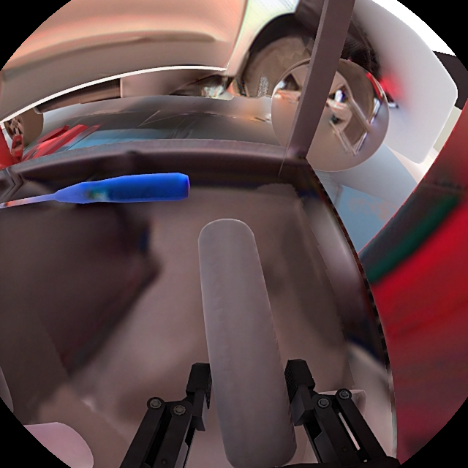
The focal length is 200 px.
Input: Please estimate the fingertips' distance from the blue screwdriver at [90, 191].
A. 122 millimeters
B. 227 millimeters
Output: B. 227 millimeters
